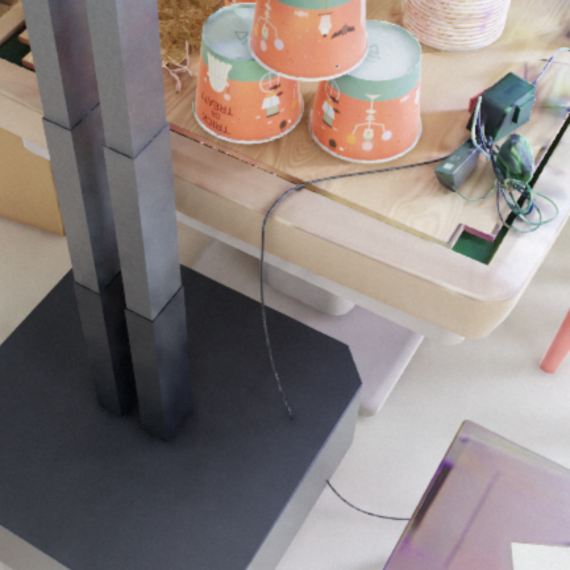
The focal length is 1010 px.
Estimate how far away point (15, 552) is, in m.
1.70
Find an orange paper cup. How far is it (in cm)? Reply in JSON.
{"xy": [319, 24], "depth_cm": 126.7}
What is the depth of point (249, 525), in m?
1.62
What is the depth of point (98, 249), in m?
1.42
